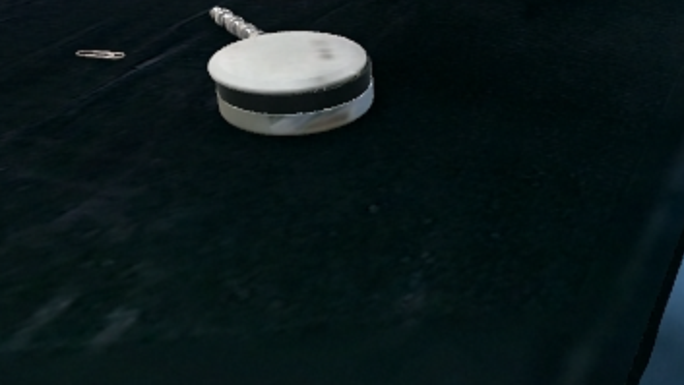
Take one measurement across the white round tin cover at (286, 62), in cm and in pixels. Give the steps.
Physical span: about 7.2 cm
Edge pixels: (209, 62), (366, 62)
Apparent span = 366 - 209 = 157 px
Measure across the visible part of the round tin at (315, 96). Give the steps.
Physical span: about 6.9 cm
Edge pixels: (222, 116), (371, 85)
Apparent span = sqrt((371 - 222)^2 + (116 - 85)^2) = 152 px
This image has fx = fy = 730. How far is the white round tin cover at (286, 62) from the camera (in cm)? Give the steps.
Depth = focal length * physical span / apparent span = 730 * 7.2 / 157 = 33.5 cm
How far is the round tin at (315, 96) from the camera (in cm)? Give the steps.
Depth = focal length * physical span / apparent span = 730 * 6.9 / 152 = 33.1 cm
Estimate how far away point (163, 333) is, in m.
0.215
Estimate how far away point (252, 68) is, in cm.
32.8
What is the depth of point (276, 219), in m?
0.268
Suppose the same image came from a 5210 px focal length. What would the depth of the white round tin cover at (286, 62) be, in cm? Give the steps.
Depth = focal length * physical span / apparent span = 5210 * 7.2 / 157 = 238.9 cm
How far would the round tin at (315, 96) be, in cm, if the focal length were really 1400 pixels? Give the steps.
Depth = focal length * physical span / apparent span = 1400 * 6.9 / 152 = 63.6 cm
